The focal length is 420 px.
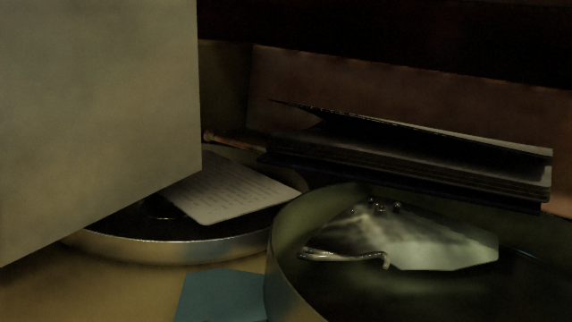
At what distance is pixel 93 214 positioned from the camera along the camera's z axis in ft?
0.475

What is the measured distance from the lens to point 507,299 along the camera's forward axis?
14.9 centimetres

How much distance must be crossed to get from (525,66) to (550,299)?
0.415 m

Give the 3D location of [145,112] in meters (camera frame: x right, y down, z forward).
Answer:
(-0.051, -0.018, 0.152)

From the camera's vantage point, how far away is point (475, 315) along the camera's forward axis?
137mm

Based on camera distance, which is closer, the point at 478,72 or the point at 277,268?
the point at 277,268

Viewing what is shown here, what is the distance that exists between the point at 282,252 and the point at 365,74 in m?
0.159

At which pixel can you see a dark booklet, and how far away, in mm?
(508, 175), 157 mm

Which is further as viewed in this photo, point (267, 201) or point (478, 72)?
point (478, 72)

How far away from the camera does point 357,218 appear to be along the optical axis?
17.2 centimetres

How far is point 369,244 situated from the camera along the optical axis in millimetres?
158

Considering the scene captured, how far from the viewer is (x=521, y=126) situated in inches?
9.20

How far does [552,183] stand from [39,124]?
24.6 centimetres

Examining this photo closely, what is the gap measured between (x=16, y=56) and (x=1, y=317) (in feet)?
0.231

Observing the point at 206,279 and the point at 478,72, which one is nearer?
the point at 206,279

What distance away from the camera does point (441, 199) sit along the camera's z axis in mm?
195

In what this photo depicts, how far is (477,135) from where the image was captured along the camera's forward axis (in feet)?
0.810

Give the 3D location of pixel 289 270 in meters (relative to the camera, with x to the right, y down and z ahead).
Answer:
(0.001, 0.039, 0.150)
